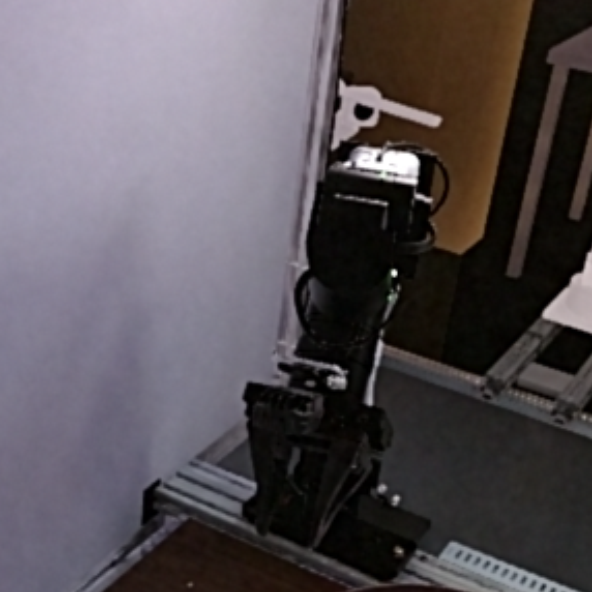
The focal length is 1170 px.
Which is nearer to the camera, would you say: the point at (x=572, y=524) or the point at (x=185, y=73)?
point at (x=185, y=73)

please estimate depth for the point at (x=226, y=338)
Give it in feet. Digits only.
4.8

Of the point at (x=524, y=348) and the point at (x=42, y=541), which is a longer way from the camera?
point at (x=524, y=348)

